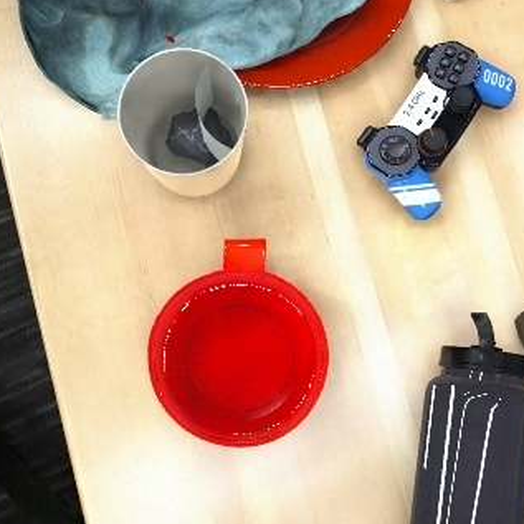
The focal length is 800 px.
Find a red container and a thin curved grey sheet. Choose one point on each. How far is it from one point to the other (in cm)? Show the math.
Red container: pixel (227, 372), depth ≈ 65.4 cm
Thin curved grey sheet: pixel (200, 101), depth ≈ 64.3 cm
Gap in the image plane ≈ 21.9 cm
Depth gap = 65.4 - 64.3 = 1.1 cm
Total distance = sqrt(gap in the image plane^2 + depth gap^2) = sqrt(21.9^2 + 1.1^2) = 21.9 cm
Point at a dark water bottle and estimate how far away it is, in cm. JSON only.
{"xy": [498, 452], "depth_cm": 60.6}
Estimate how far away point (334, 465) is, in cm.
68.9
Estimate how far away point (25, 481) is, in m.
1.532
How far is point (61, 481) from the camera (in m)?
1.618
